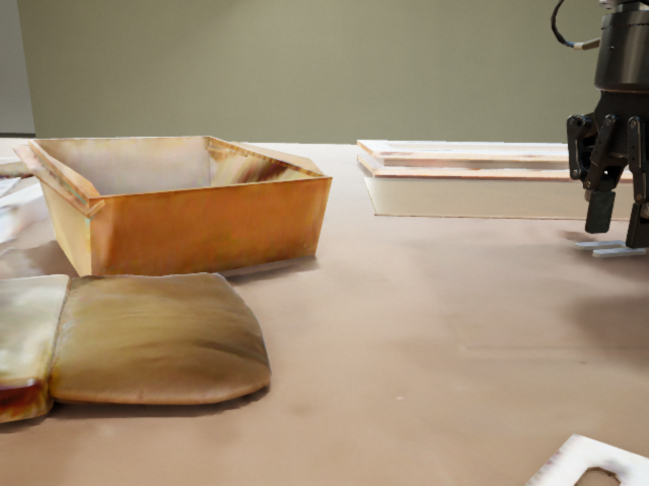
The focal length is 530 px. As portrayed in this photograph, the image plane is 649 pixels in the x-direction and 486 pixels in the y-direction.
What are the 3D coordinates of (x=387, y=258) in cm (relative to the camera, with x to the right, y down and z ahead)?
(5.2, 1.3, 43.4)

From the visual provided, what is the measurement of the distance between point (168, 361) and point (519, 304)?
22.9cm

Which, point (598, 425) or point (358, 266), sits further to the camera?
point (358, 266)

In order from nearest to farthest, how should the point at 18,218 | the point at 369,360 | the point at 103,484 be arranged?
the point at 103,484, the point at 369,360, the point at 18,218

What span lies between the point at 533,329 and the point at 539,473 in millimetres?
131

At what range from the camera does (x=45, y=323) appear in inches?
10.32

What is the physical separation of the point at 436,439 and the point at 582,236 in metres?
0.367

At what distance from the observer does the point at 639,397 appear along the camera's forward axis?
0.818ft

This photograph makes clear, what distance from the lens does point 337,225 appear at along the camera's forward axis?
0.530m

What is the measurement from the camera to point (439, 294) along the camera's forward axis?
36.5cm

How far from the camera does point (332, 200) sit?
2.081ft

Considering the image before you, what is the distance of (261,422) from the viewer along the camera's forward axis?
0.225m

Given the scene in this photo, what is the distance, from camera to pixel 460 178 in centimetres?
79.8

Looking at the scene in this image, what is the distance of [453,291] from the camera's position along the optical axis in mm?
370

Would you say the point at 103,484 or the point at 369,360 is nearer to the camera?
the point at 103,484

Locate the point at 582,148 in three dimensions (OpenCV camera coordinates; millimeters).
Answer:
(236, -87, 486)

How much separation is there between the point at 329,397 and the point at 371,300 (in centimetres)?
11.7
